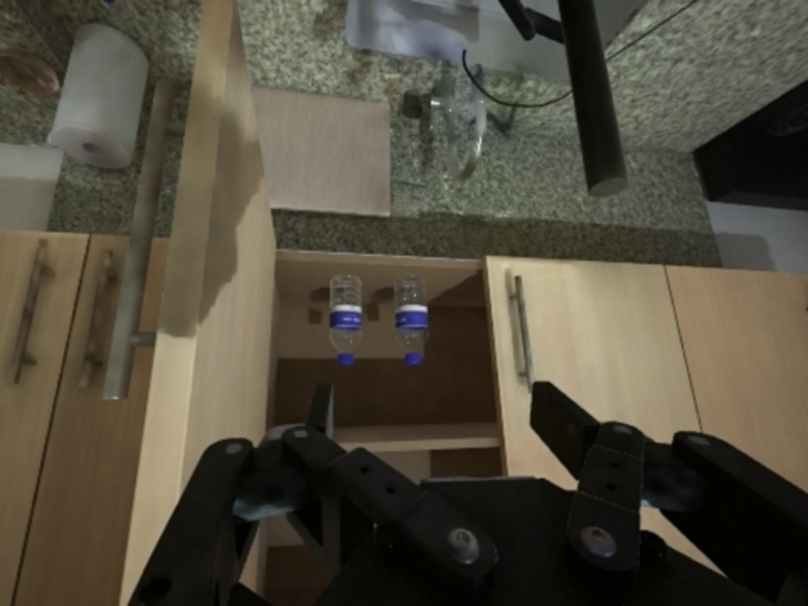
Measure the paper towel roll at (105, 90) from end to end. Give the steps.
Physical size ≈ 31.7 cm
Opposite edges: (87, 163), (120, 32)
Size in the image = √((120 − 87)² + (163 − 32)²) = 135 px
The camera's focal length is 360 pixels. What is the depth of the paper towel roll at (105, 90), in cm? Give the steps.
Depth = focal length × physical size / size in the image = 360 × 31.7 / 135 = 84.5 cm
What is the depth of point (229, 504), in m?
0.083
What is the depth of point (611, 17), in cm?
90.0
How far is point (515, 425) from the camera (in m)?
0.624
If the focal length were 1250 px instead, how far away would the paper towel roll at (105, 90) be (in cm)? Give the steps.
Depth = focal length × physical size / size in the image = 1250 × 31.7 / 135 = 293.5 cm
